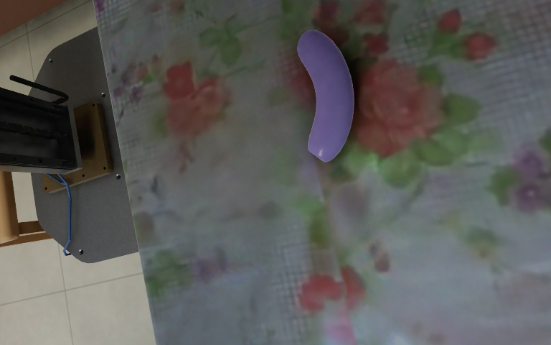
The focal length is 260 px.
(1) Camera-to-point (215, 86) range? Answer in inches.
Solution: approx. 7 in
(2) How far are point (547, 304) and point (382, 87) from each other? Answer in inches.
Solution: approx. 5 in
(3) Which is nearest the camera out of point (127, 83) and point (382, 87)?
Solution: point (382, 87)
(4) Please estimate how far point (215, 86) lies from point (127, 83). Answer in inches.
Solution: approx. 3 in
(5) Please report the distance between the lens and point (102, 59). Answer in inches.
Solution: approx. 24 in
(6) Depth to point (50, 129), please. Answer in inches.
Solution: approx. 22 in
